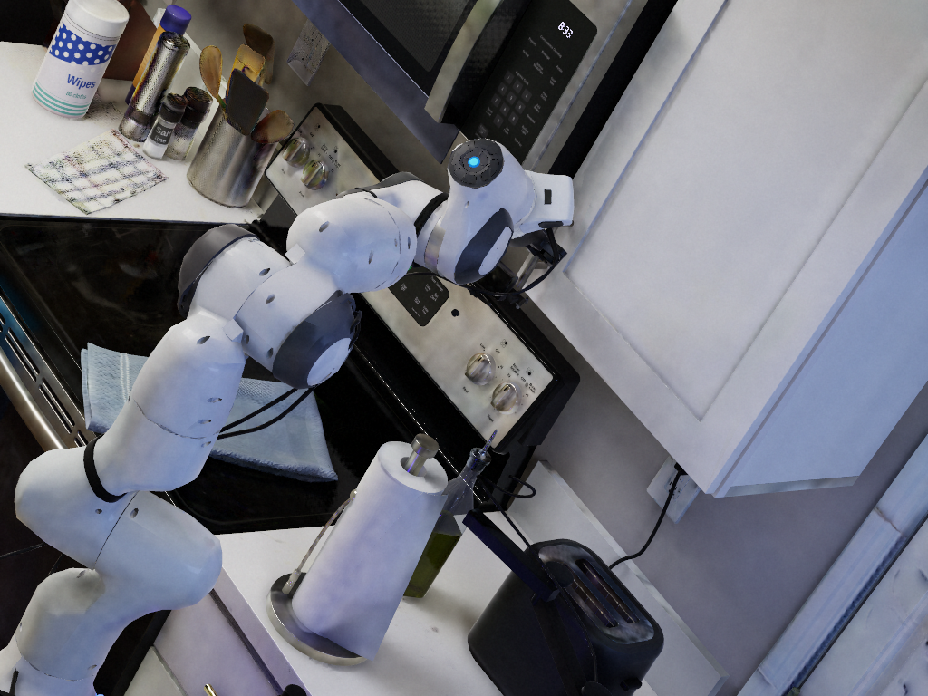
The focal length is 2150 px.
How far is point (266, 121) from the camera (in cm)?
374.9
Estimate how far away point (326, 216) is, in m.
2.40
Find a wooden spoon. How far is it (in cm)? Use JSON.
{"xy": [278, 131], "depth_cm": 373.7}
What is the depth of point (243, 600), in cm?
299.9
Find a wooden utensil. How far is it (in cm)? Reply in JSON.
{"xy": [206, 60], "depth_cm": 378.8}
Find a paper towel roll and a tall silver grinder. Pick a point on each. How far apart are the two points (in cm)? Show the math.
Paper towel roll: pixel (331, 594), depth ≈ 295.0 cm
Tall silver grinder: pixel (173, 57), depth ≈ 383.9 cm
Offset in the image plane ≈ 91.9 cm
Depth offset = 383.9 - 295.0 = 88.9 cm
Distance = √(offset in the image plane² + depth offset²) = √(91.9² + 88.9²) = 127.9 cm
